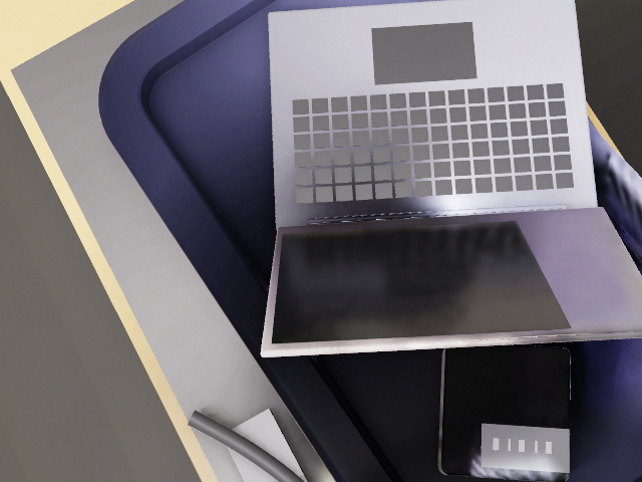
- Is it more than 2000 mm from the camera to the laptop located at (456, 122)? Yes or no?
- no
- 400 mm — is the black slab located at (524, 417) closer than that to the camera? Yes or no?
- no
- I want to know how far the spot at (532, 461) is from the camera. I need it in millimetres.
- about 861 mm
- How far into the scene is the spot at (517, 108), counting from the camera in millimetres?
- about 963 mm
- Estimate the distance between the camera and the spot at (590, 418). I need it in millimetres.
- about 911 mm
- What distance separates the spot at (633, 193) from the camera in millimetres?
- about 949 mm
